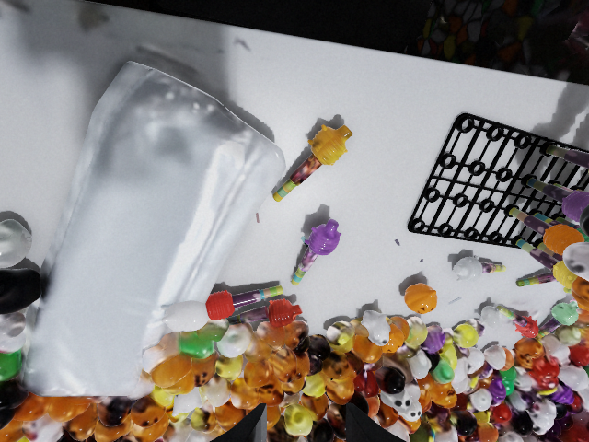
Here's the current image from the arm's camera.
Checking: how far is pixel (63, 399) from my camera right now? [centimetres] 32.9cm
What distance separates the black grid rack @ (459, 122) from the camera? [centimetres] 28.9cm
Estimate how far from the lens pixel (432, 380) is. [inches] 16.3in
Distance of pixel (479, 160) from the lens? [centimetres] 31.4cm
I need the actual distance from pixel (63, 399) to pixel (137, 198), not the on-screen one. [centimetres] 24.1cm
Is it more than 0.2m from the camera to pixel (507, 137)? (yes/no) Yes
